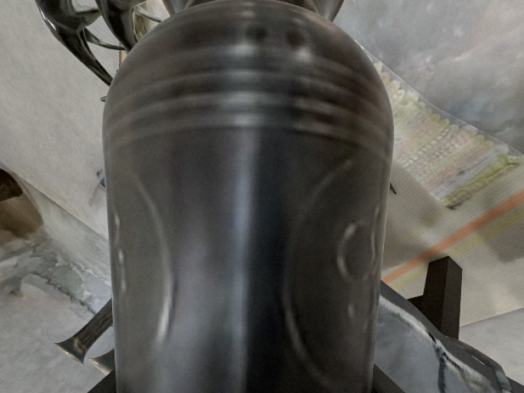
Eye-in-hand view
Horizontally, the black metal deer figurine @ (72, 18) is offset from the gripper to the left.
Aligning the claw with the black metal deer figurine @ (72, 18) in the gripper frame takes 216 millimetres left and 220 millimetres up.
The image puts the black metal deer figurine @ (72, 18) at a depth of 271 millimetres.
